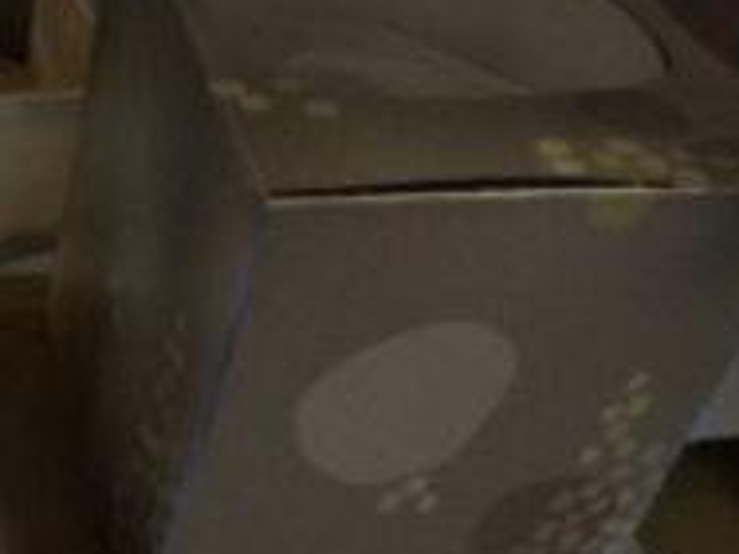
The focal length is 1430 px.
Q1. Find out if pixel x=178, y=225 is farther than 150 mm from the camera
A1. Yes.

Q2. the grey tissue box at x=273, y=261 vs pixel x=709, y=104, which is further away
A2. Pixel x=709, y=104.

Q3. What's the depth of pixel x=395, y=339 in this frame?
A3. Approximately 259 mm.

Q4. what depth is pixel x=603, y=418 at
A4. Approximately 297 mm.

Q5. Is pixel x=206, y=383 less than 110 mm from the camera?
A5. No.

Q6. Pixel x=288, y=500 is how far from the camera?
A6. Approximately 283 mm.

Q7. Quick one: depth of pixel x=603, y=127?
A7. Approximately 265 mm.

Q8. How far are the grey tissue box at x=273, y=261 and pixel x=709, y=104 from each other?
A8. Approximately 96 mm.

